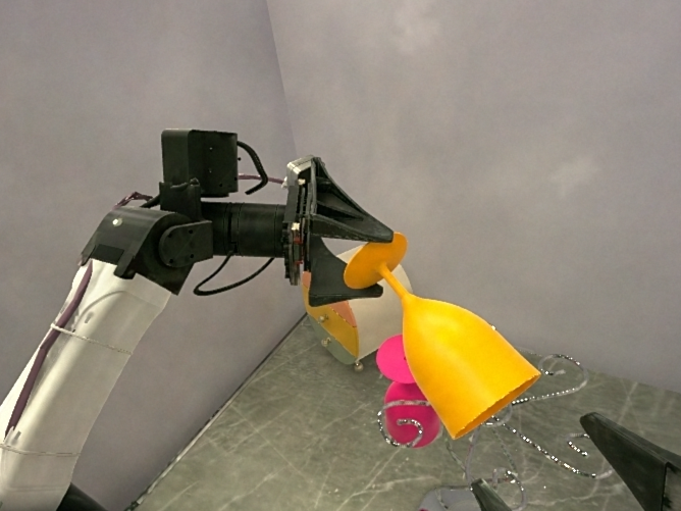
What depth does the camera see pixel (10, 429) at, in centimetres? A rough figure will do.
Answer: 26
Which is closer to where the photo was taken from, the yellow-orange wine glass located at (457, 347) or pixel (160, 494)?
Answer: yellow-orange wine glass located at (457, 347)
distance camera pixel (393, 306)
Measure in centimetres. A rough figure will do.
Answer: 85
How far is pixel (454, 320) from me, looking through this camera, in centimetres? A rough figure will do.
Answer: 30
What's the distance to pixel (470, 412) from the camera position, in centimetres? A rough figure will do.
Answer: 27
How far away does pixel (427, 367) sit from the point where this was shot, in centimetres? A rough figure will do.
Answer: 30
